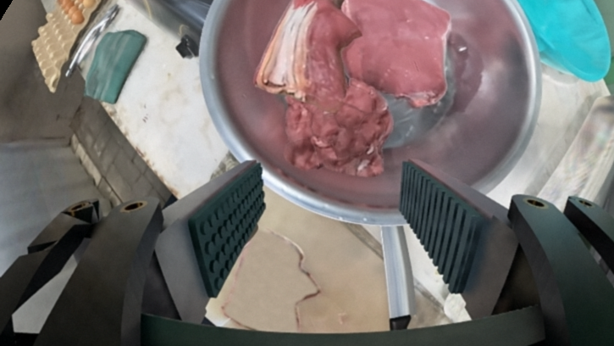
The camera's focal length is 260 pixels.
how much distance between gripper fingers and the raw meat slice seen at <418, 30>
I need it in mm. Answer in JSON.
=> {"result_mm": 192}
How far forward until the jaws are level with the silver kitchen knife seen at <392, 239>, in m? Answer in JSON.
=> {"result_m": 0.13}
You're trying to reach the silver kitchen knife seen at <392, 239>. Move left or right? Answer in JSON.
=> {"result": "right"}
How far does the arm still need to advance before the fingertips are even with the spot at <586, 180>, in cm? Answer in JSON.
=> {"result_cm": 5}
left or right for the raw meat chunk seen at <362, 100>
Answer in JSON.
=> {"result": "right"}
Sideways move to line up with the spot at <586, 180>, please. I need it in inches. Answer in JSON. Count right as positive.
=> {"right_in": 10}
